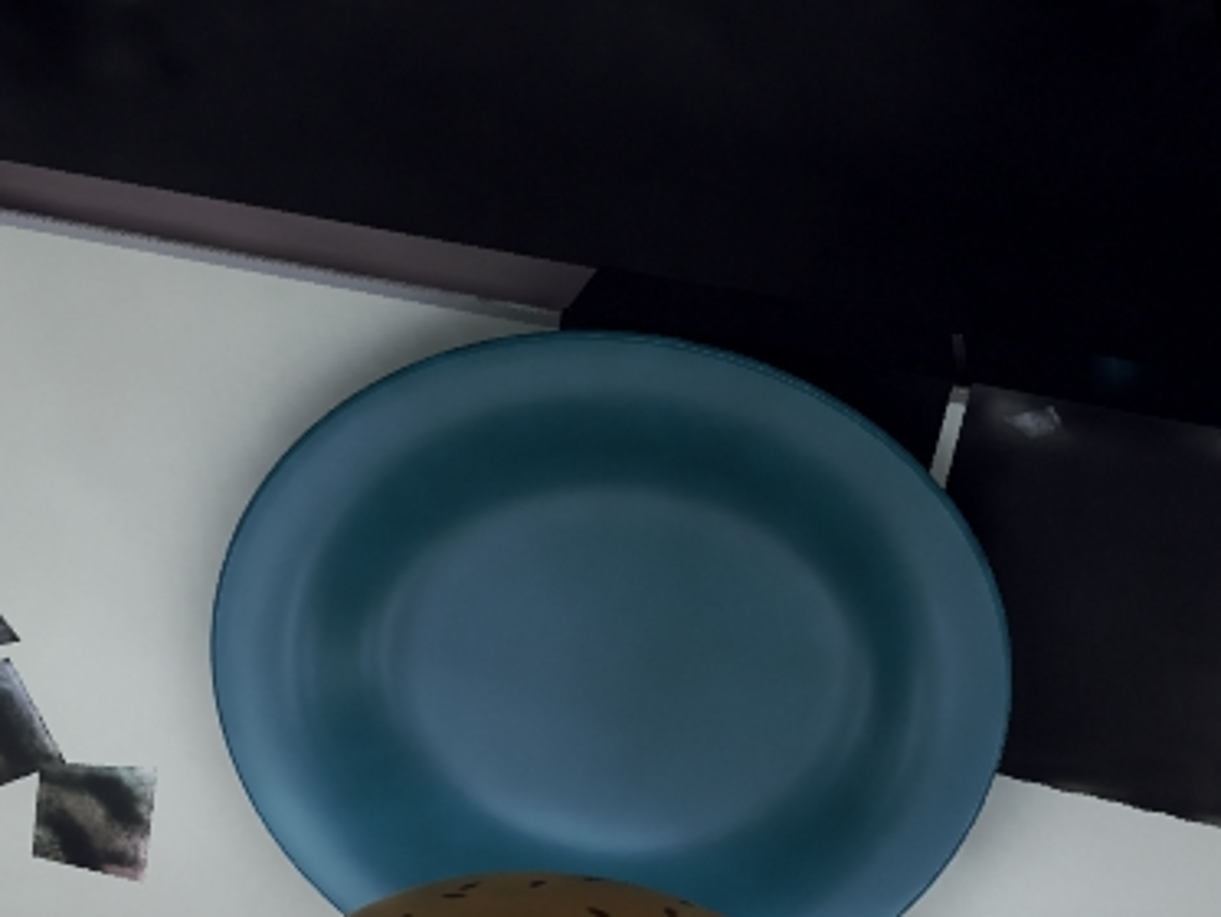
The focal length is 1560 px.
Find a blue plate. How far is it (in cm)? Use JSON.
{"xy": [653, 614], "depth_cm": 20.2}
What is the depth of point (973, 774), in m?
0.197
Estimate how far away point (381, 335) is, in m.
0.199
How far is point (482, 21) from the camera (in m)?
0.933
